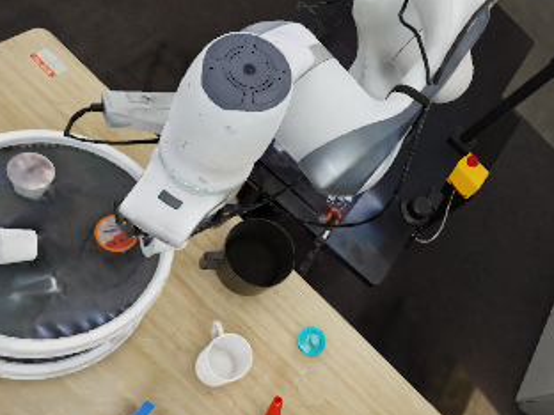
How far do you reckon the point at 434,146 is from the black pot at 253,252? Measure in m. about 0.67 meters
Checking: how far is the point at 158,38 from the point at 235,2? Measure in m. about 0.40 meters
The point at 158,38 further away than the white mug at 228,348? yes
distance from camera to the point at 490,38? Measure in m. about 1.77 meters
Compute the depth of the black pot at 253,252 in camera coordinates. Measure in m. about 1.08 meters
The point at 434,146 or the point at 235,2, which one's closer? the point at 434,146
What is the distance between the camera and the point at 256,350? Measure in m. about 1.01 meters
